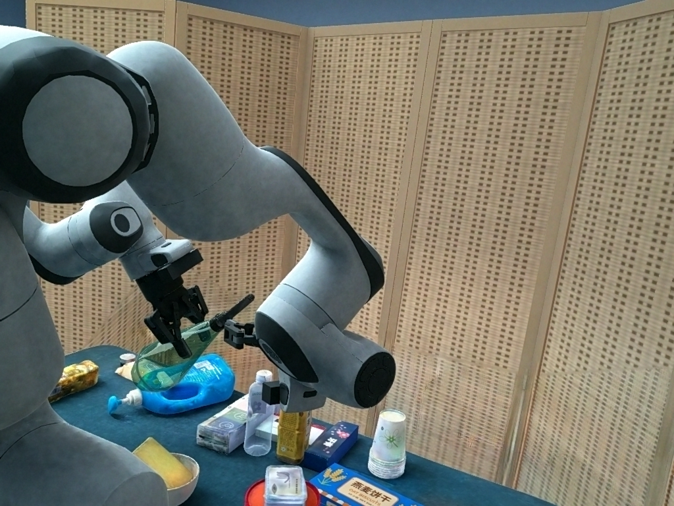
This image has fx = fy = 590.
Q1. Compute the depth of the paper cup near (383, 450) in camera coordinates.
A1. 1.18 metres.

Q2. how far away is the green bottle near (147, 371) from the camera in this shot
A2. 1.13 metres.

Q3. Depth of the point at (564, 56) from the viewer?
A3. 1.50 metres.

Q4. Compare the point at (42, 430) with the clear water bottle near (265, 414): which one is closer to the camera?
A4. The point at (42, 430).

